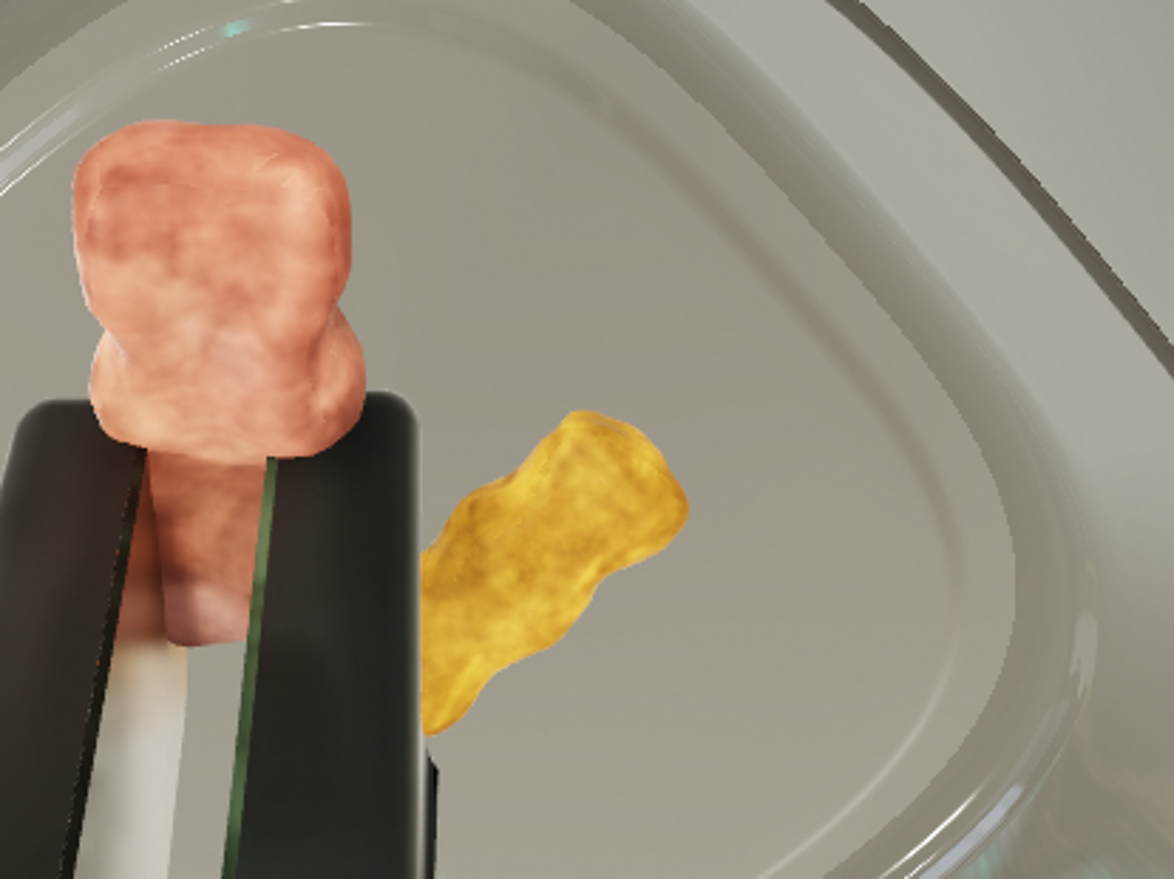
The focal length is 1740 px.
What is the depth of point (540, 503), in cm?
12.6
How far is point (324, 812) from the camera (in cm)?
6.3
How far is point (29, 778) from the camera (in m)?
0.064
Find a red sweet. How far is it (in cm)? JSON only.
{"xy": [222, 296], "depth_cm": 7.3}
